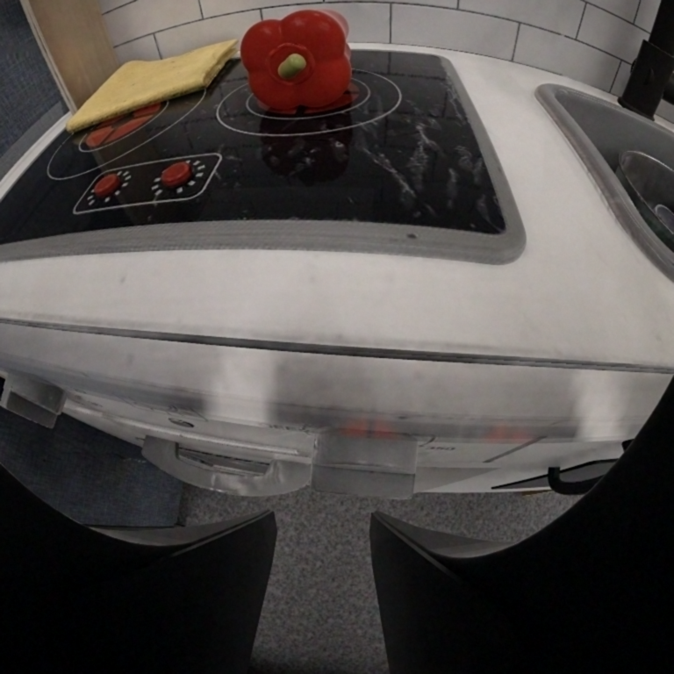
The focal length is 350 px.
<question>From the camera, how far is the red capsicum at (x=305, y=68) in millimeters?</question>
<answer>110 mm</answer>
<question>Please estimate how far the red capsicum at (x=305, y=68) lies from the point at (x=111, y=479). In millimeters, please.</question>
<answer>556 mm</answer>
<question>I want to know how far the point at (x=51, y=227) is from the point at (x=259, y=194). In millimeters, please.</question>
<answer>97 mm</answer>
<question>What's the camera's distance to the yellow cloth at (x=134, y=81) in millimeters?</question>
<answer>173 mm</answer>
